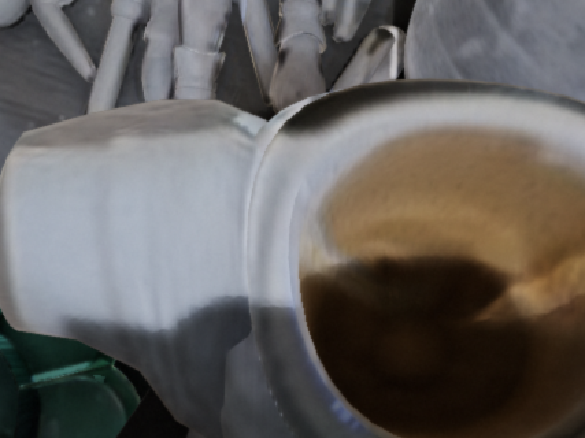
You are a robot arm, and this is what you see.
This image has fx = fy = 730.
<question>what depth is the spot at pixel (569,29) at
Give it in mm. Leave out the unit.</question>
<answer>140</answer>
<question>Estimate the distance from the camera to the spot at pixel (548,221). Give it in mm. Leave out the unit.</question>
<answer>90</answer>
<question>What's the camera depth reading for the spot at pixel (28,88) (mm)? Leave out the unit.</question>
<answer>240</answer>
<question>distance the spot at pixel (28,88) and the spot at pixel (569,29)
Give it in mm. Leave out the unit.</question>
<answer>172</answer>
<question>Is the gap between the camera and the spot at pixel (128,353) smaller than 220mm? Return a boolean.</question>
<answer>True</answer>
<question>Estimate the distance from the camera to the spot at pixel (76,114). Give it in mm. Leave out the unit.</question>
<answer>239</answer>
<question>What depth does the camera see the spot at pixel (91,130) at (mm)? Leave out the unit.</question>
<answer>85</answer>
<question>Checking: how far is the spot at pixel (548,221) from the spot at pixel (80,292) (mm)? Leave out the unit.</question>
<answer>57</answer>
